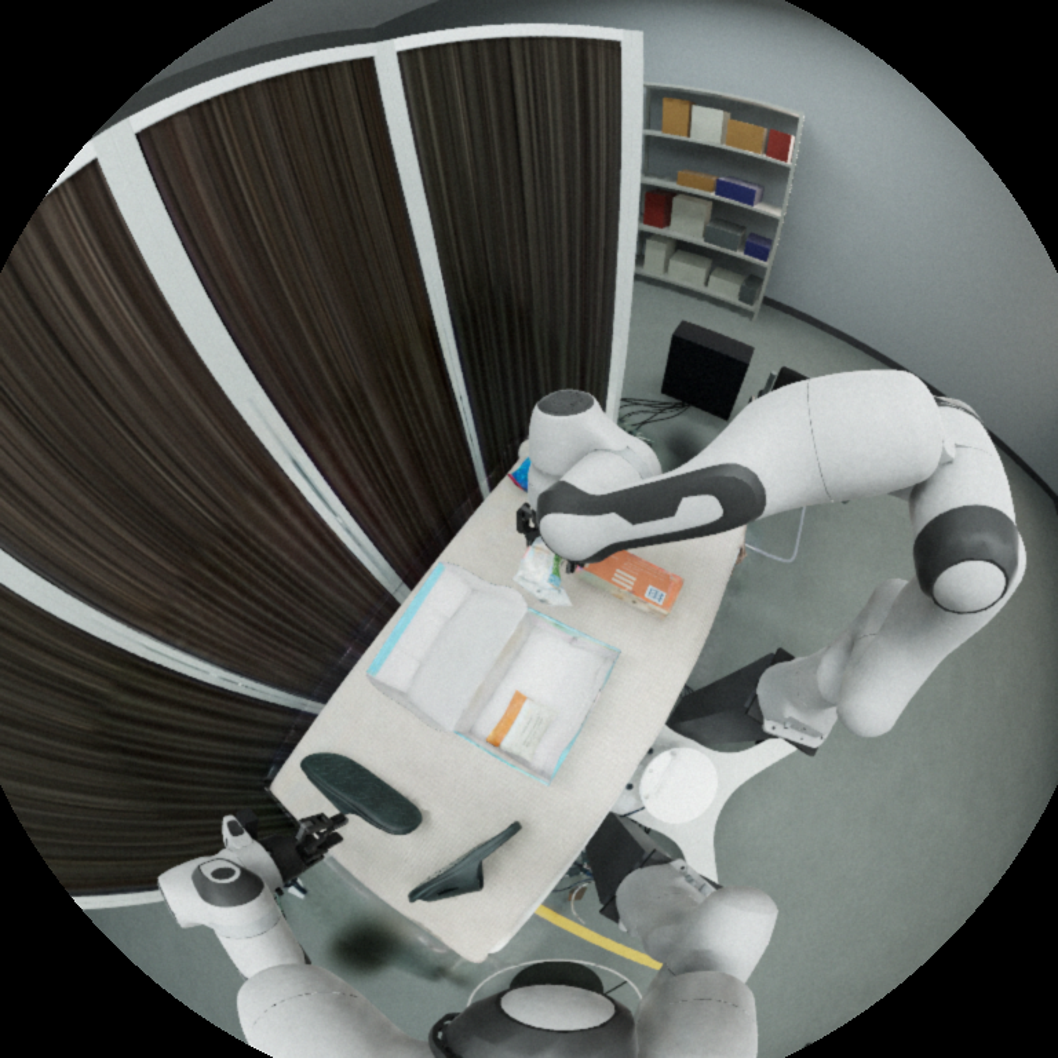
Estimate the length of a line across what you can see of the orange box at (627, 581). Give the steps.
Actual span ≈ 9.8 cm
Opposite edges: (619, 599), (639, 558)
Apparent span = sqrt((639 - 619)^2 + (599 - 558)^2) = 46 px
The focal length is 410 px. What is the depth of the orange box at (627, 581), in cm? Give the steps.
Distance from the camera = focal length * actual span / apparent span = 410 * 9.8 / 46 = 87.3 cm
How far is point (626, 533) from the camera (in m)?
0.380
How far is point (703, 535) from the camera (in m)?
0.335
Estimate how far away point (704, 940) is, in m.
0.248
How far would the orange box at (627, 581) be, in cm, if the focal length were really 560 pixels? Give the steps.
Distance from the camera = focal length * actual span / apparent span = 560 * 9.8 / 46 = 119.3 cm
